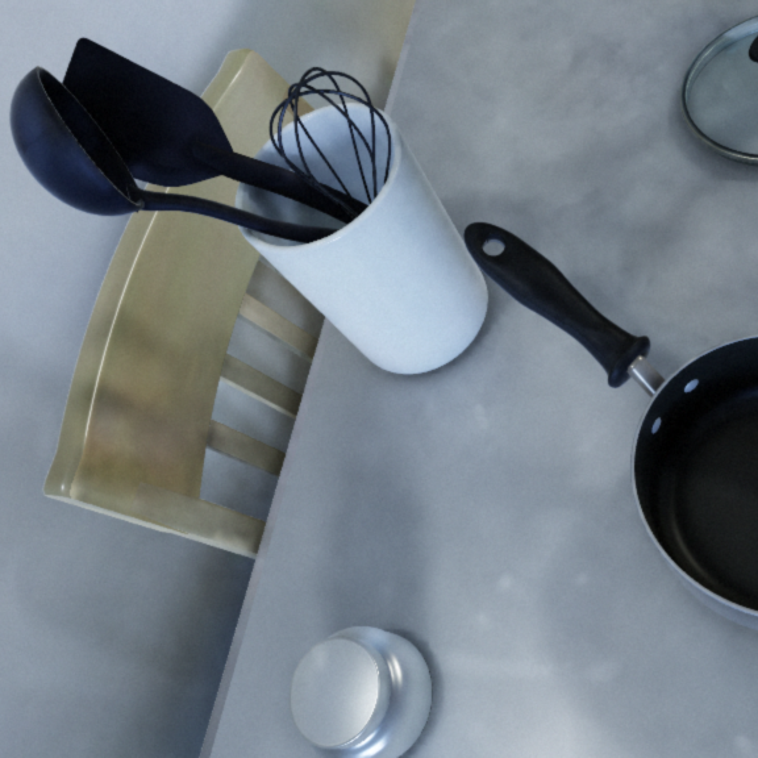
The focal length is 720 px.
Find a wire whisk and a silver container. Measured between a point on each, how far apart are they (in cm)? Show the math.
Wire whisk: at (344, 207), depth ≈ 45.8 cm
Silver container: at (324, 682), depth ≈ 43.5 cm
Offset across the image ≈ 29.4 cm
Depth offset = 45.8 - 43.5 = 2.3 cm
Straight-line distance = sqrt(offset across the image^2 + depth offset^2) = sqrt(29.4^2 + 2.3^2) = 29.5 cm
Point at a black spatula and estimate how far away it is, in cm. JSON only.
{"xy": [155, 151], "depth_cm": 44.0}
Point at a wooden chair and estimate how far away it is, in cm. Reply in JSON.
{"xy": [150, 392], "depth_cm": 53.9}
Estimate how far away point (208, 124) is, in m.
0.45
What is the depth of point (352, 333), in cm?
53.1
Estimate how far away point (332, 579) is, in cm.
53.3
